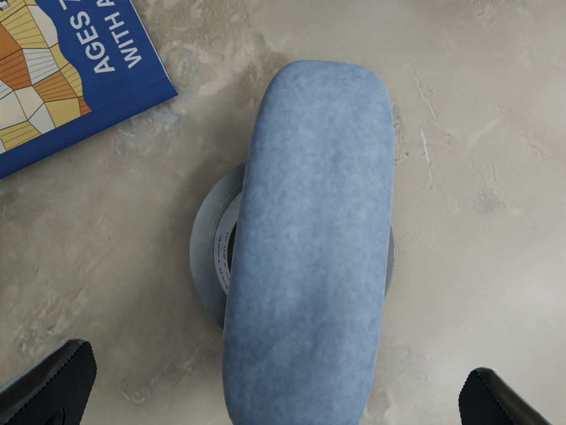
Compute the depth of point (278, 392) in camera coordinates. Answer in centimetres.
Around 14.8 cm
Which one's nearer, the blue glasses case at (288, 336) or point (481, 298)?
The blue glasses case at (288, 336)
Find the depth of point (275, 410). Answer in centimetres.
Around 14.8 cm
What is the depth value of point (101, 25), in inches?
Around 9.0 in
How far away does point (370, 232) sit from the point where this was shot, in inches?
Around 6.1 in
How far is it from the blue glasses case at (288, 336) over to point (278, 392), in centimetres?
Around 2.1 cm
